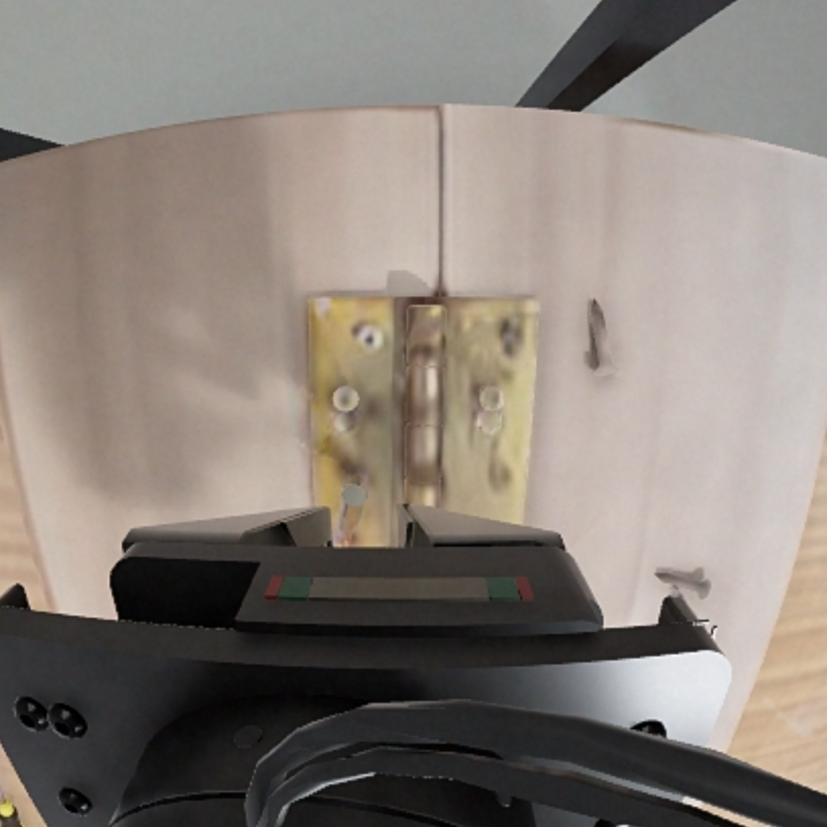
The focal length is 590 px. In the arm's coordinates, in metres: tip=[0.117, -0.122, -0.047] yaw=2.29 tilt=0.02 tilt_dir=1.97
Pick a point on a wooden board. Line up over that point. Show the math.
Wooden board: pixel (149, 334)
Where the gripper would land: (374, 477)
Error right in the image ≈ -0.079 m
Error up in the image ≈ 0.052 m
Image right, in the arm's axes = (cos(yaw), sin(yaw)) = (cos(2.29), sin(2.29)) = (-0.659, 0.752)
Image up, in the arm's axes = (-sin(yaw), cos(yaw)) = (-0.752, -0.659)
Move = error right * image right + error up * image up = -0.079 * (-0.659, 0.752) + 0.052 * (-0.752, -0.659) = (0.013, -0.094) m
Goal = tip + move = (0.117, -0.122) + (0.013, -0.094) = (0.130, -0.216) m
Length of the move = sqrt(0.013^2 + (-0.094)^2) = 0.095 m
Already lined up (within 0.02 m)? 0.095 >= 0.02, so no
